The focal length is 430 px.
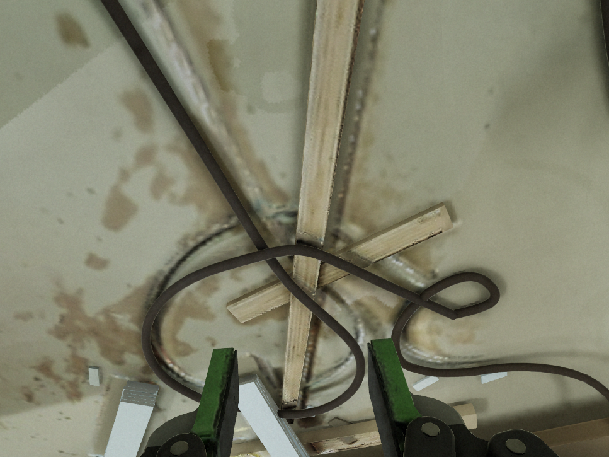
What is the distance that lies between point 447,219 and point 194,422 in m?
0.227

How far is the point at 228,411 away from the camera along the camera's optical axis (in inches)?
5.13

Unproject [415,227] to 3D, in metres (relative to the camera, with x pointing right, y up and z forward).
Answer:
(0.077, 0.001, 0.298)

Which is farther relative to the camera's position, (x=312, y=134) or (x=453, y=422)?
(x=312, y=134)

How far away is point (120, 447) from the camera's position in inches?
15.67

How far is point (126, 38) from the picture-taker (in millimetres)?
216

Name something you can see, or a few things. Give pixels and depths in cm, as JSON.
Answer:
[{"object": "short wooden batten", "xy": [402, 239], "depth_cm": 30.3}, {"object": "long wooden batten", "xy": [339, 44], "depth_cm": 21.9}, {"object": "dark cord", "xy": [343, 265], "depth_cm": 29.8}]

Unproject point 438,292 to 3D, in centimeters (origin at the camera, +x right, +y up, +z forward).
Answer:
(10.3, -4.9, 33.3)

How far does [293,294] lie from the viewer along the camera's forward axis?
0.308 meters

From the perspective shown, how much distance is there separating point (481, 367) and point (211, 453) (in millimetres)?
338

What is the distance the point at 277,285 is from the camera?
0.319 m

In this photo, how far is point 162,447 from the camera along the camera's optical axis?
0.354ft

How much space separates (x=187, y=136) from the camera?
0.248 metres

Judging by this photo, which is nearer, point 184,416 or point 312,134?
point 184,416

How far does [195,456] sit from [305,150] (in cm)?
18.0

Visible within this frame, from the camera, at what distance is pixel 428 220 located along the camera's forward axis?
29.6 centimetres

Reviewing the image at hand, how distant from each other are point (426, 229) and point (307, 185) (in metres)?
0.094

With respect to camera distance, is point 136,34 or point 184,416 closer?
point 184,416
